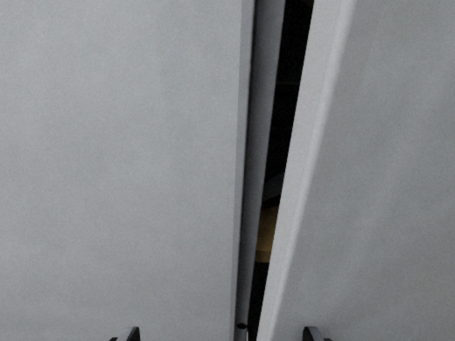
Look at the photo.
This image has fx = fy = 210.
the surface at (259,196) offset above or below gripper aim (wrist camera): 4.9 cm up
the surface at (213,159) side relative to gripper (left/right): left
gripper advance needed to reach the surface at (213,159): 7.8 cm
the surface at (213,159) vertical alignment error from the gripper's centerline, hand camera: 8.8 cm up
